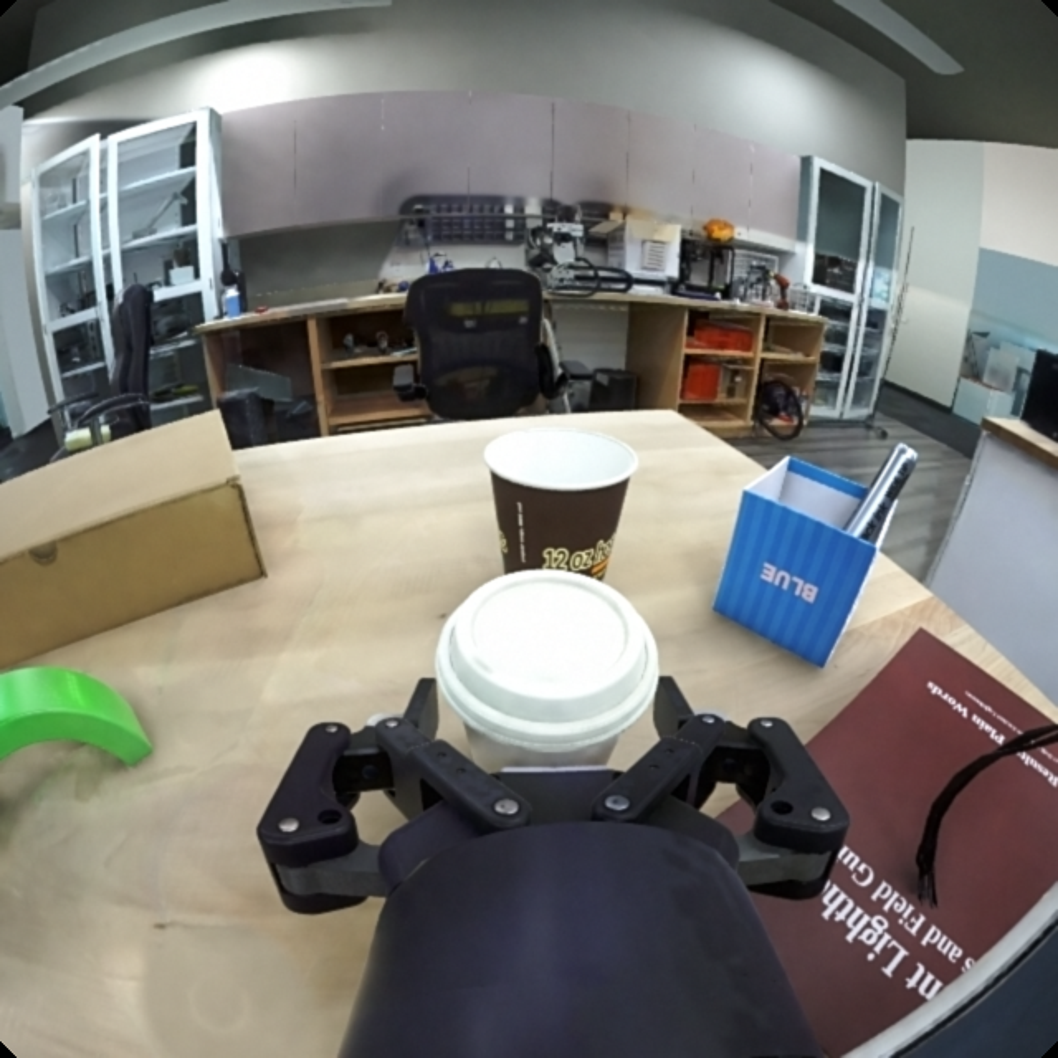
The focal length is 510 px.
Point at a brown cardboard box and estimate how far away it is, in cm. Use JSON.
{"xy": [197, 536], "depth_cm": 30.8}
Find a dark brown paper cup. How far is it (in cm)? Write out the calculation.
Location: (576, 526)
Edge pixels: (494, 497), (622, 508)
Apparent size = sqrt((622 - 494)^2 + (508 - 497)^2) = 128 px
Physical size: about 7.3 cm
Depth = focal length * physical size / apparent size = 510 * 7.3 / 128 = 29.1 cm
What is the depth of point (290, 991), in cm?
12.1
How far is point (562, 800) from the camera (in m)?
0.11
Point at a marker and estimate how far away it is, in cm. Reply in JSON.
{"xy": [875, 506], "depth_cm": 28.0}
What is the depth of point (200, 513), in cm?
30.3
